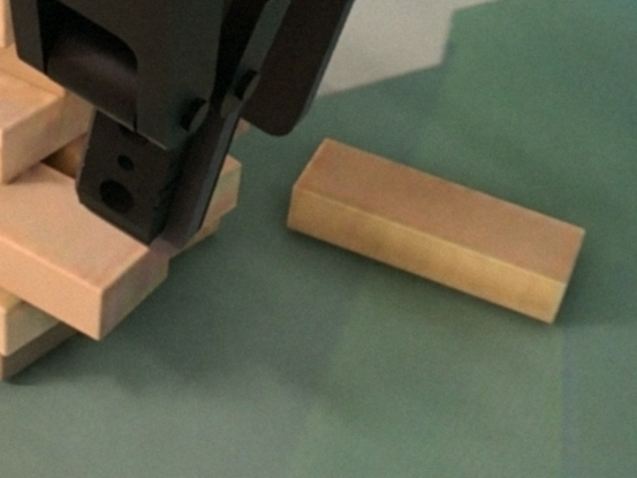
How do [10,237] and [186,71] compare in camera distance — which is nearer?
[186,71]

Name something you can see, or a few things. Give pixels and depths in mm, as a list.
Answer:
- wooden block (407, 204): 348 mm

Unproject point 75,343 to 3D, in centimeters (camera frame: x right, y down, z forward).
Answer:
(-5.7, 2.5, 31.6)

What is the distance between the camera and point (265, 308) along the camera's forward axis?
13.16 inches

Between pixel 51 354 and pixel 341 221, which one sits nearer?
pixel 51 354

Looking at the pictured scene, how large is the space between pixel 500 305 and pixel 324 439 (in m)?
0.07

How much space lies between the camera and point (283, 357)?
0.32 metres

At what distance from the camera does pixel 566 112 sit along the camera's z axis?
418 mm

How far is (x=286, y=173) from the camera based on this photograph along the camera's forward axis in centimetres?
37.5

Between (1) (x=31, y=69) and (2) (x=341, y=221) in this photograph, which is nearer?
(1) (x=31, y=69)

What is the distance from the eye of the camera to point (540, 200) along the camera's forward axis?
1.256 ft

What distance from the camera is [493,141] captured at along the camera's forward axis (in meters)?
0.40

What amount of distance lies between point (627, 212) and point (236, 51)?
0.22 metres

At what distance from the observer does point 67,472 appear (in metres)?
0.29

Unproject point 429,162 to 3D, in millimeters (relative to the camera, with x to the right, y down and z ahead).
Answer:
(32, -22, 388)

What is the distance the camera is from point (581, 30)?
0.46 metres

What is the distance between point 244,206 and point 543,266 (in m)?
0.08

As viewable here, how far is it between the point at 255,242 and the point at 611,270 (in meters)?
0.10
